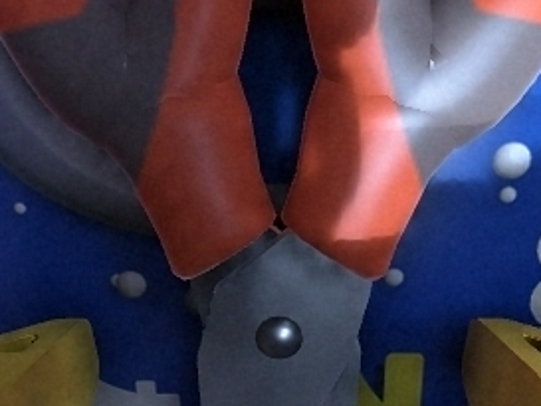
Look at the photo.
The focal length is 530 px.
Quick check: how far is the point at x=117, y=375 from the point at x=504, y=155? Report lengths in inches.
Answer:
3.1 inches
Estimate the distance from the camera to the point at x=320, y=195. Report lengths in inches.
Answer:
2.9 inches
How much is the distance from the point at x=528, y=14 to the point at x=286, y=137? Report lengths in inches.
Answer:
1.5 inches
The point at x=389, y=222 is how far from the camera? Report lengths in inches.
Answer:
3.0 inches
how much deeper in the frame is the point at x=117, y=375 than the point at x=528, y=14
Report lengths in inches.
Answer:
1.4 inches
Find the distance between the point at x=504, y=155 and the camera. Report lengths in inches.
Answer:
3.3 inches
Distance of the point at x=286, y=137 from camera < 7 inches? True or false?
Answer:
true
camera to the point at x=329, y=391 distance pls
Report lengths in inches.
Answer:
3.5 inches
